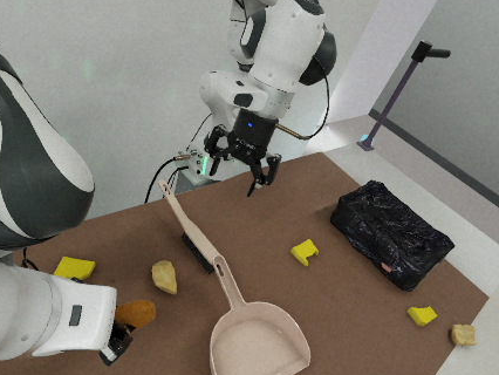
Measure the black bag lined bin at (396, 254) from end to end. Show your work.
Physical size ~ 33.4 cm
Edges: (347, 193), (431, 270)
Size in the image = sqrt((431 - 347)**2 + (270 - 193)**2) = 114 px
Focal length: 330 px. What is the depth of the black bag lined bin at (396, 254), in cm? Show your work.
Distance from the camera = focal length * physical size / size in the image = 330 * 33.4 / 114 = 96.7 cm
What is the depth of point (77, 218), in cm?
31.4
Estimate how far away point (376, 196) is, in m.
1.188
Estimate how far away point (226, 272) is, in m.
0.775
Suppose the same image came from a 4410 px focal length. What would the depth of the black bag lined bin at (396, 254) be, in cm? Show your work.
Distance from the camera = focal length * physical size / size in the image = 4410 * 33.4 / 114 = 1292.1 cm
